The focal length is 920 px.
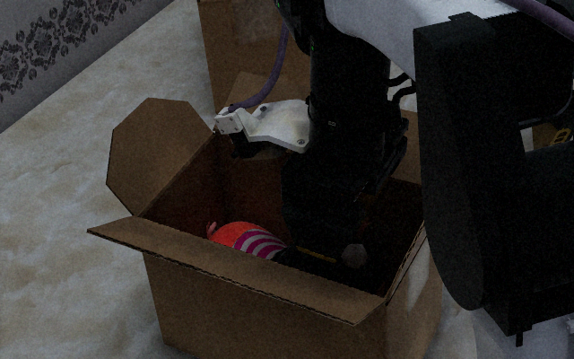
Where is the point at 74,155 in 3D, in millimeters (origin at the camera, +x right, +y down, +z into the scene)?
(-255, -29, 1102)

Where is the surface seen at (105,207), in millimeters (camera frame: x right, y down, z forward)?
(-203, 32, 1027)

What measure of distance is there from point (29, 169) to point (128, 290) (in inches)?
9.80

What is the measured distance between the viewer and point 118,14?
4.183 ft

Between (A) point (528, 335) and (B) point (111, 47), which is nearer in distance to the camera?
(A) point (528, 335)

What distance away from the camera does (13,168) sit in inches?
42.99

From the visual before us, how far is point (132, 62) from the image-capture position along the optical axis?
1.247 m

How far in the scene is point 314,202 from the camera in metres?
0.695

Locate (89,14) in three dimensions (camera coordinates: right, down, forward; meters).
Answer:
(-0.264, -0.220, 1.225)

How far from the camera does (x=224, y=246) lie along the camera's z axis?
28.73 inches

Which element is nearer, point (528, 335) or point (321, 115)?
point (528, 335)

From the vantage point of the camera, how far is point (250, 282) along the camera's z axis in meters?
0.659

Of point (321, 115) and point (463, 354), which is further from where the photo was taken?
point (463, 354)

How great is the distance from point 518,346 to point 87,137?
0.804 m

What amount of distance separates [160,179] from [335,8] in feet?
0.989

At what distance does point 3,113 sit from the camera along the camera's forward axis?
1145 millimetres

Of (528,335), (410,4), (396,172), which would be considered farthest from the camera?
(396,172)

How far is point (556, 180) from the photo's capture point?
0.390 meters

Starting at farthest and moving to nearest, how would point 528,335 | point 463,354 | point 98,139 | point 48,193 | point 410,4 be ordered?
point 98,139, point 48,193, point 463,354, point 410,4, point 528,335

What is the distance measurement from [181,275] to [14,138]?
1.476 feet

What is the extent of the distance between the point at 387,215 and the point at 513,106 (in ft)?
1.439

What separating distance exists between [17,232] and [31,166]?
11.2cm

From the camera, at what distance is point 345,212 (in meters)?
0.681
